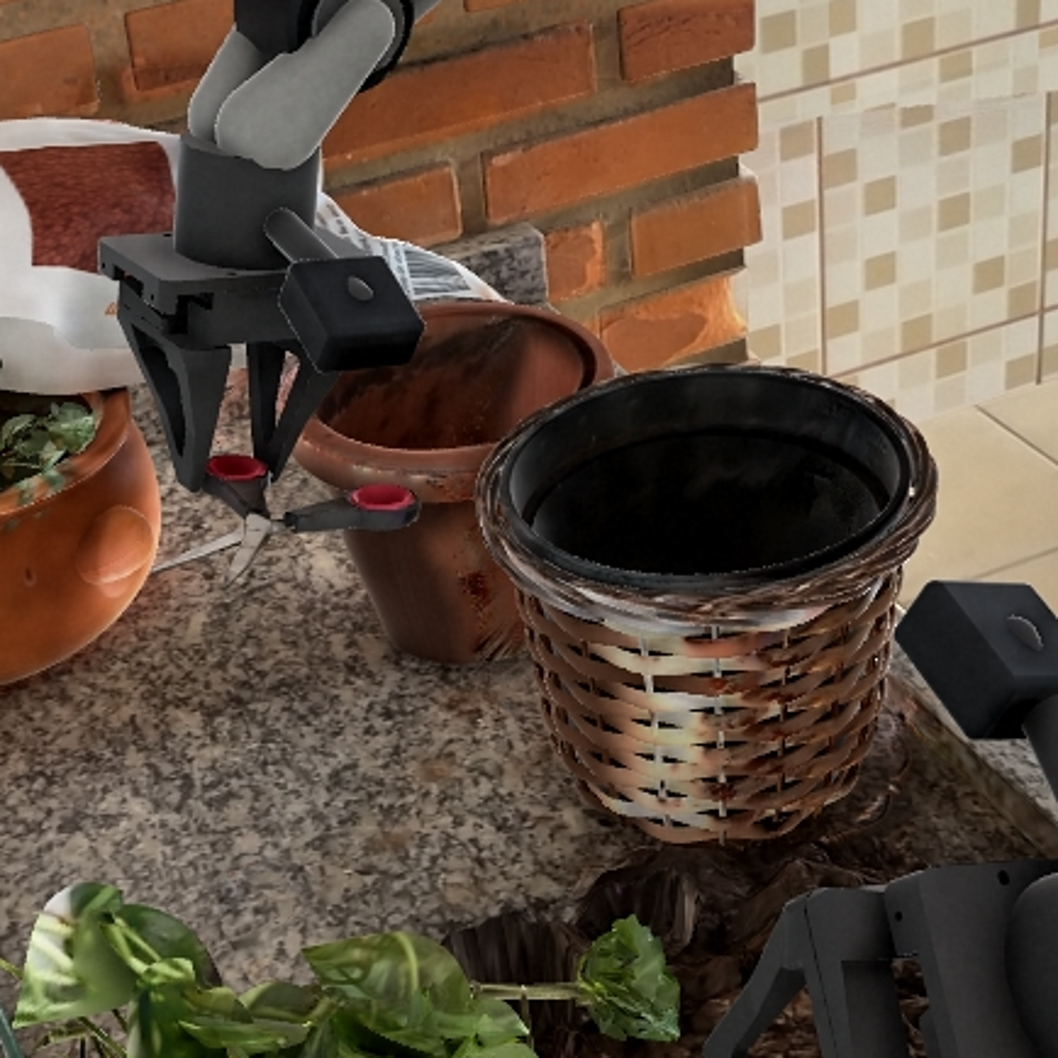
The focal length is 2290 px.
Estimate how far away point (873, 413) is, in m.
1.08
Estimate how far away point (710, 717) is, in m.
1.02
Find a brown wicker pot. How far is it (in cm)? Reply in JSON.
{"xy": [708, 661], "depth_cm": 100.3}
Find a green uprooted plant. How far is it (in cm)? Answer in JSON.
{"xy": [184, 1020], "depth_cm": 75.9}
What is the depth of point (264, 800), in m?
1.14
